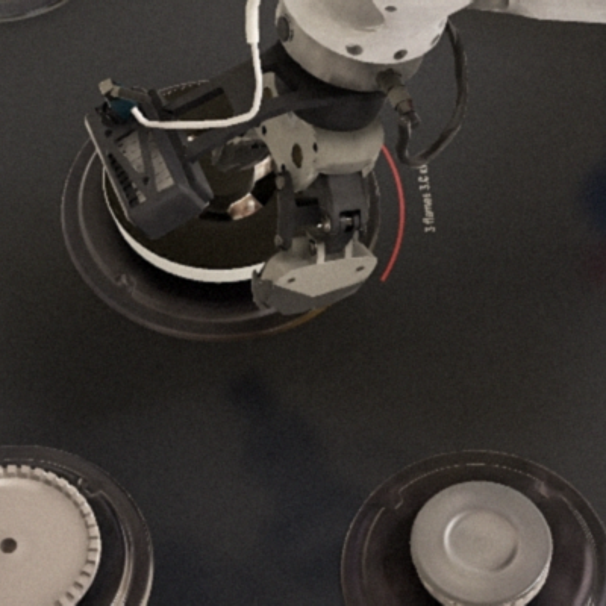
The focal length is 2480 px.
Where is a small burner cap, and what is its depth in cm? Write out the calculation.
Position in the image: (477, 555)
Opposite edges: (410, 543), (551, 543)
Apparent size = 551 - 410 = 141 px
Physical size ≈ 7.5 cm
Depth = focal length * physical size / apparent size = 2480 * 7.5 / 141 = 131.9 cm
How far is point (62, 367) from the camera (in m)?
1.401
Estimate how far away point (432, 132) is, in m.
1.505
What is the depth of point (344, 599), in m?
1.329
